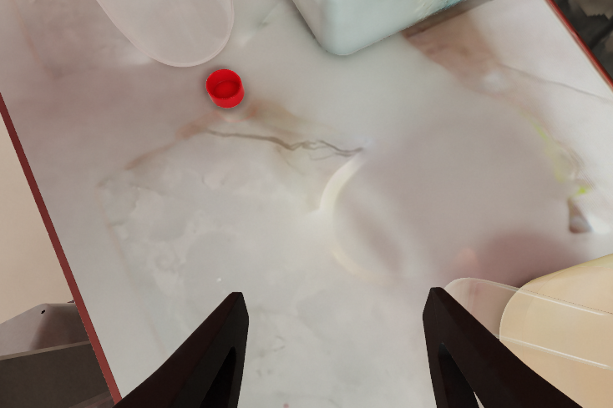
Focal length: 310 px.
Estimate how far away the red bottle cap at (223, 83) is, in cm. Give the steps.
Actual size ≈ 3.3 cm
Opposite edges: (219, 70), (231, 107)
Size in pixels = √((231 − 219)² + (107 − 70)²) = 39 px
Distance = focal length × actual size ÷ size in pixels = 310 × 3.3 ÷ 39 = 26.2 cm
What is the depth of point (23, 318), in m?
0.79
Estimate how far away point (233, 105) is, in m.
0.28
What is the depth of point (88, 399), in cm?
57.0
